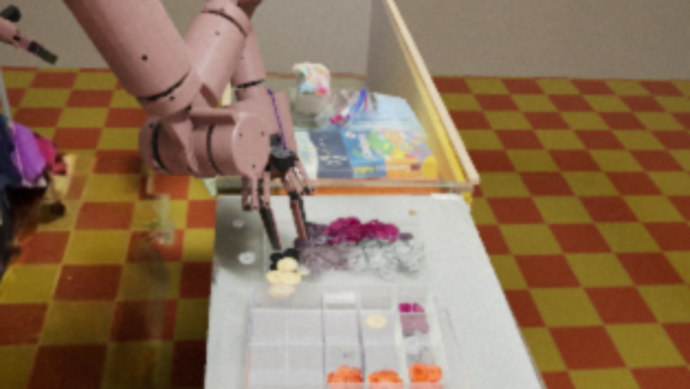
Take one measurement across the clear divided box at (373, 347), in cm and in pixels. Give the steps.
Real size ≈ 23.3 cm
Endpoints: (248, 347), (443, 347)
Size in pixels = 443 - 248 = 195 px
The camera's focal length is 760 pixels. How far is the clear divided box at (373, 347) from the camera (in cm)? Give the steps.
Distance from the camera = focal length × real size / size in pixels = 760 × 23.3 / 195 = 90.8 cm
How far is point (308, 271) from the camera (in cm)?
105.9
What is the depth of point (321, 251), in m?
1.098
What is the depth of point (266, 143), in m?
0.806
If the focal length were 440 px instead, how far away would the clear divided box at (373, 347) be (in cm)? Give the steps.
Distance from the camera = focal length × real size / size in pixels = 440 × 23.3 / 195 = 52.6 cm
